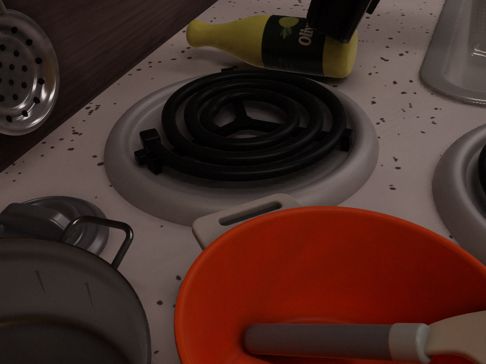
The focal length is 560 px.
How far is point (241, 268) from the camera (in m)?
0.166
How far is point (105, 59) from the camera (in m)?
0.342
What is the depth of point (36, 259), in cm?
16.5
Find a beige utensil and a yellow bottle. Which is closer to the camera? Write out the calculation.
Beige utensil: pixel (417, 350), depth ~ 13.7 cm
Yellow bottle: pixel (303, 46), depth ~ 32.7 cm
Compare the depths: 13.7 < 32.7
Answer: beige utensil
